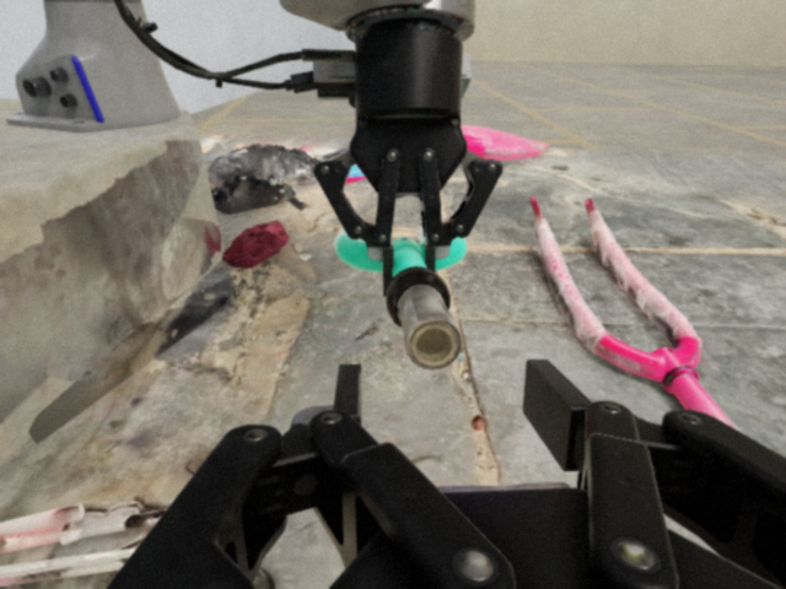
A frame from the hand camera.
gripper tip distance to the black headset cup: 0.09 m
finger alignment to the pink white rod at x=64, y=533: left by 0.24 m; down by 0.17 m
the pink bicycle fork at x=640, y=362 approach depth from the fingertips: 0.25 m
